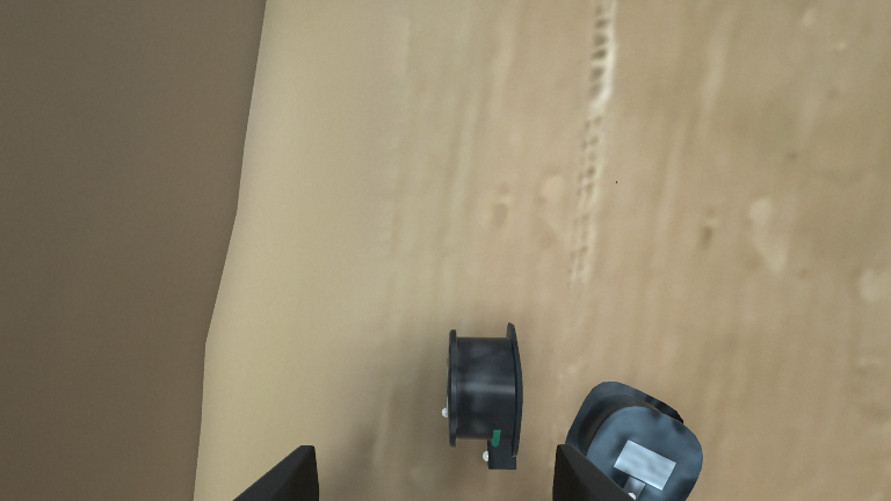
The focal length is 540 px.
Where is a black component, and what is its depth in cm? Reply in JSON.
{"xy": [491, 403], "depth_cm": 15.6}
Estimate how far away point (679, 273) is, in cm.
18.3
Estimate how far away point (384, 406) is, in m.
0.187
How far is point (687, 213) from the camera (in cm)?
18.2
